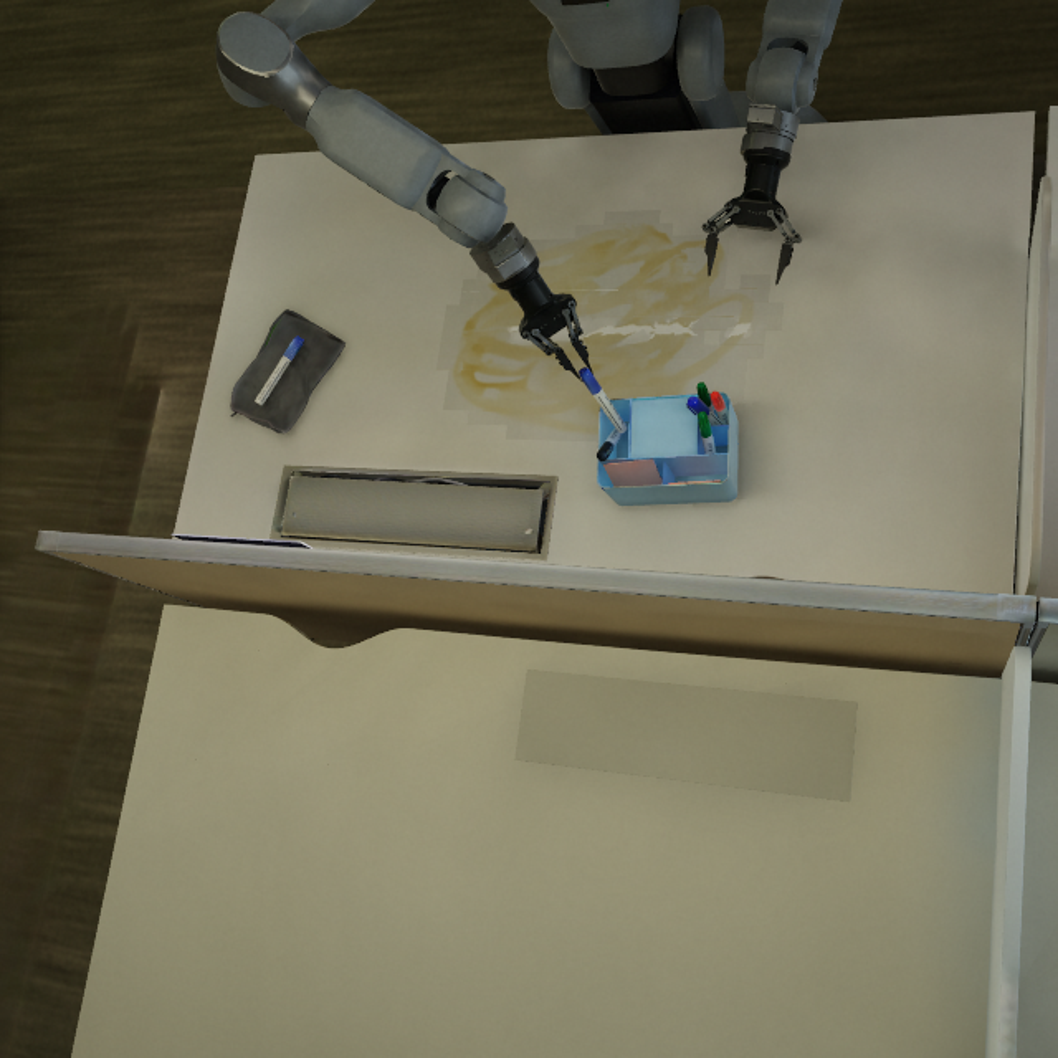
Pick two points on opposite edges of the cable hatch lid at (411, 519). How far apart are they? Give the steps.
True span ≈ 10.3 cm
Endpoints: (410, 543), (414, 483)
Span in pixels = sqrt((414 - 410)^2 + (543 - 483)^2) = 60 px
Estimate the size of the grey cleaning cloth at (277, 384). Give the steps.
True span ≈ 20.6 cm
Endpoints: (255, 422), (315, 324)
Span in pixels = sqrt((315 - 255)^2 + (422 - 324)^2) = 115 px
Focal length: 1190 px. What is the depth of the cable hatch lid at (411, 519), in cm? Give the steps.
Distance from the camera = focal length * true span / span in pixels = 1190 * 10.3 / 60 = 204.3 cm
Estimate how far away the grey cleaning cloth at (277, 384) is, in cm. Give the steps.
Distance from the camera = focal length * true span / span in pixels = 1190 * 20.6 / 115 = 213.2 cm
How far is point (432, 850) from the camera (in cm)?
183.3
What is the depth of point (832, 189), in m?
1.895
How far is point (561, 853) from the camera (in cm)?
177.0
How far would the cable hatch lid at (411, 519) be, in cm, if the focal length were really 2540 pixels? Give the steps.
Distance from the camera = focal length * true span / span in pixels = 2540 * 10.3 / 60 = 436.0 cm
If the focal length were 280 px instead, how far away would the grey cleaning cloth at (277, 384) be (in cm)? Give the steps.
Distance from the camera = focal length * true span / span in pixels = 280 * 20.6 / 115 = 50.2 cm
